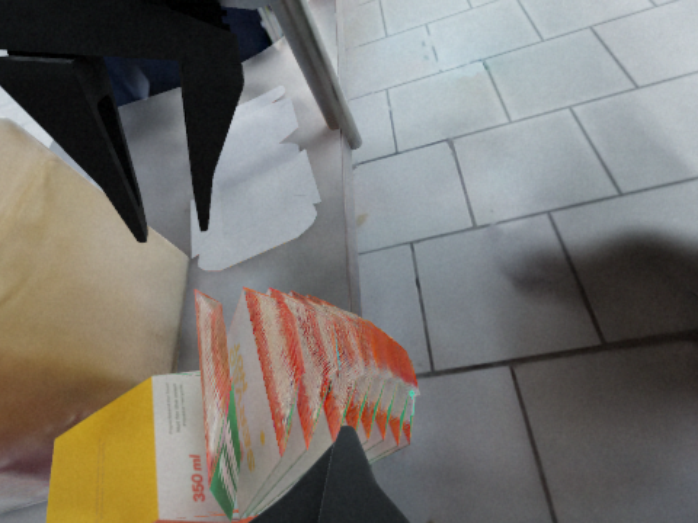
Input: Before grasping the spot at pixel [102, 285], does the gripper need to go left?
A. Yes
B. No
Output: A
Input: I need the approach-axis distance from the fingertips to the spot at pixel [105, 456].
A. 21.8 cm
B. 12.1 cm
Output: B
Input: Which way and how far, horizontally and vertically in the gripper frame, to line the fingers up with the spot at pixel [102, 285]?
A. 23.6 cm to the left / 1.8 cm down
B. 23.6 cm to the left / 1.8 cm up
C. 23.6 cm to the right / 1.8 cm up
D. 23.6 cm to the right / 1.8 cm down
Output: A
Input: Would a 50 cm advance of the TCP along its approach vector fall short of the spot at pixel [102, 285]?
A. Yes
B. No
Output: B
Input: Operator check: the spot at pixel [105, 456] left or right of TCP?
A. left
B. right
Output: A
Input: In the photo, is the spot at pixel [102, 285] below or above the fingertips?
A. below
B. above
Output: B
